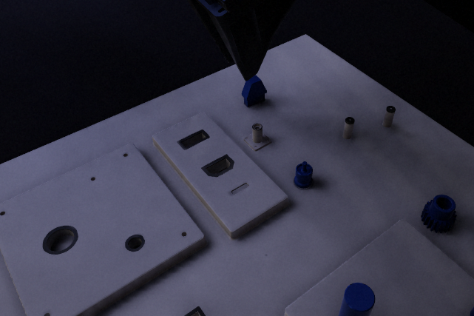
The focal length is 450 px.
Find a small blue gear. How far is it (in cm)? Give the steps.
Location: (436, 219)
Endpoints: (430, 230), (448, 196)
Size in the image = sqrt((448 - 430)**2 + (230 - 196)**2) = 38 px
True size ~ 2.7 cm
Distance = focal length * true size / size in the image = 450 * 2.7 / 38 = 32.0 cm
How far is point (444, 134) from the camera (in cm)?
38.6
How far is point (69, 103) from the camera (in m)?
0.414
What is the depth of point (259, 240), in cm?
30.8
